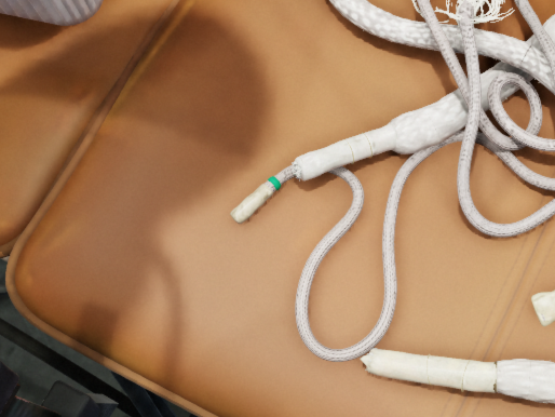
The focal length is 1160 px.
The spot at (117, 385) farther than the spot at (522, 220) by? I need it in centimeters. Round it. Looks like 75 cm.
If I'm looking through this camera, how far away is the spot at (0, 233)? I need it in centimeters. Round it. About 59 cm.
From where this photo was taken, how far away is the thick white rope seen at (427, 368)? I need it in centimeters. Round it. Roughly 54 cm.
